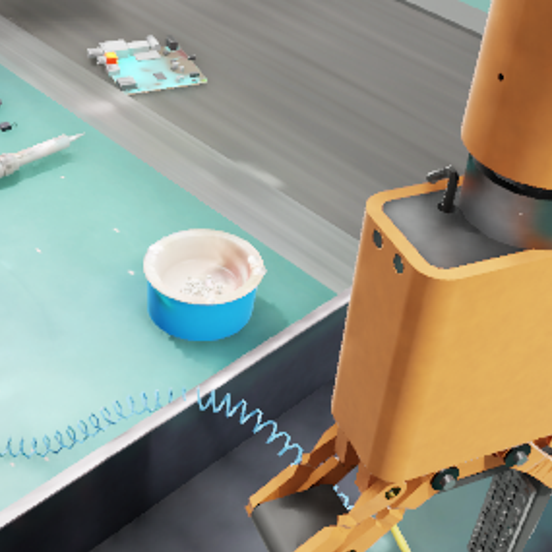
The blue container has a width of 79 mm.
Weighing the circuit board against the blue container for camera distance, the nearer is the blue container.
